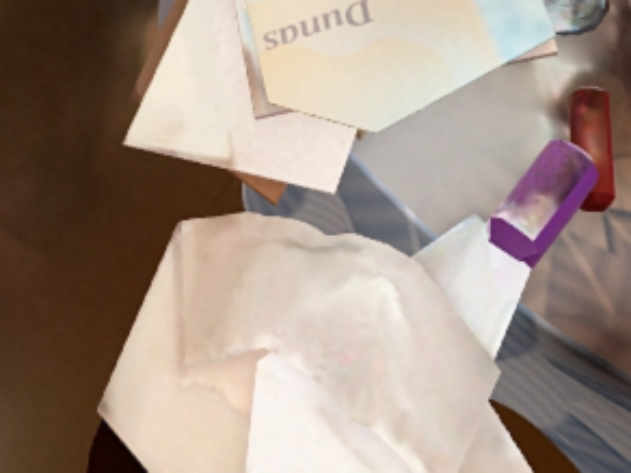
Judging from the image, the purple block at pixel (567, 184) is about 71 millimeters long.
Edge to edge, the purple block at pixel (567, 184) spans 34 millimeters.
